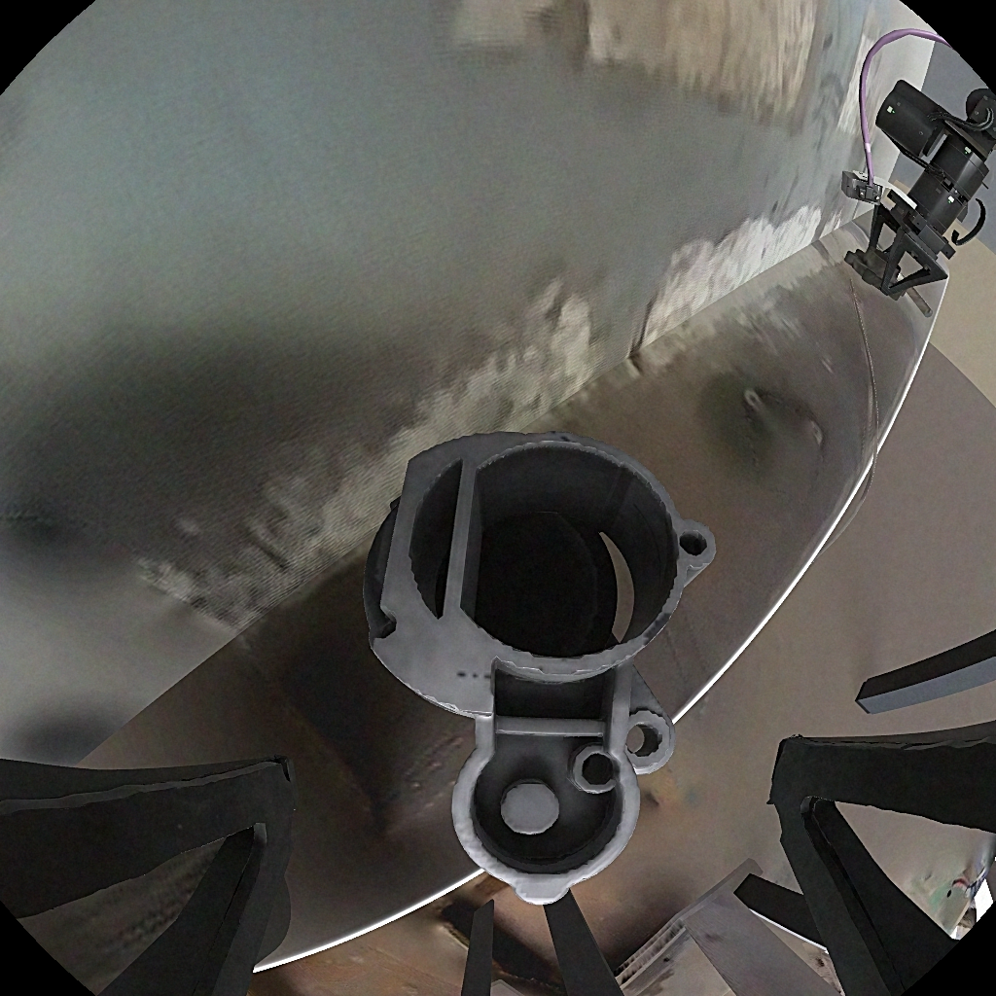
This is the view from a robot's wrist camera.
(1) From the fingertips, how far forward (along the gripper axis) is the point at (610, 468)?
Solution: 8.6 cm.
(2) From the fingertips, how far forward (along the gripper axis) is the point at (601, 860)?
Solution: 2.4 cm.
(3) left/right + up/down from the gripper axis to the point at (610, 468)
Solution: Right: 3.1 cm / up: 6.3 cm.
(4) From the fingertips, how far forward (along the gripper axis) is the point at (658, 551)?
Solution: 8.1 cm.
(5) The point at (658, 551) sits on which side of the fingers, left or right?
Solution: Right.
